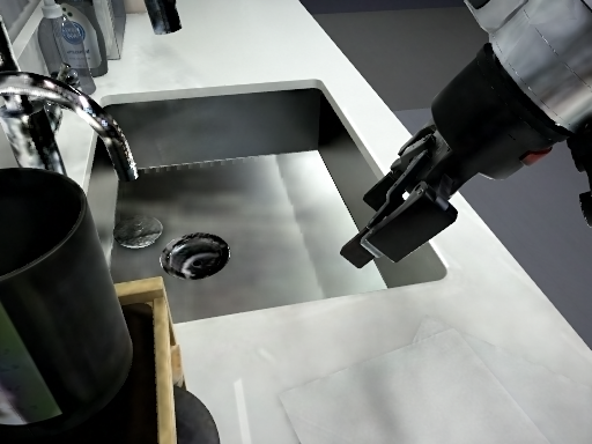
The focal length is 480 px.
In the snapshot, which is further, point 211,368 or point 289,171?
point 289,171

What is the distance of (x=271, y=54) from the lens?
3.421 ft

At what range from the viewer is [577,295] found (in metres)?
1.68

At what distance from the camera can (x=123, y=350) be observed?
19.7cm

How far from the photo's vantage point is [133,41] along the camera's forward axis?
3.602 feet

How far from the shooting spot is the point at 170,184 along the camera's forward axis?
94.9 centimetres

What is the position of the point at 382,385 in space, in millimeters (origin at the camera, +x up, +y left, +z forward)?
(-143, -75, 421)

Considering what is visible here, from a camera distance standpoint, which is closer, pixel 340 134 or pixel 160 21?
pixel 160 21

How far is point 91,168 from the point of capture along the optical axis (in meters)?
0.73

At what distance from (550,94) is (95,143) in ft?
2.26

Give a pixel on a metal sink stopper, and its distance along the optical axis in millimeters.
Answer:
[128, 230], 819 millimeters

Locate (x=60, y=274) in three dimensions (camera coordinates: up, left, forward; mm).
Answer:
(-16, 73, 150)

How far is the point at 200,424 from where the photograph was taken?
231mm

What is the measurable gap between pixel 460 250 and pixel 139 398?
0.45 meters

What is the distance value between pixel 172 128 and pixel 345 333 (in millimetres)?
635

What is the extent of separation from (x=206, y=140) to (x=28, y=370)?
2.809 ft

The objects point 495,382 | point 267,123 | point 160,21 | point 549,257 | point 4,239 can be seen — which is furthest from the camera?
point 549,257

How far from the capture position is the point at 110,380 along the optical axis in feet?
0.63
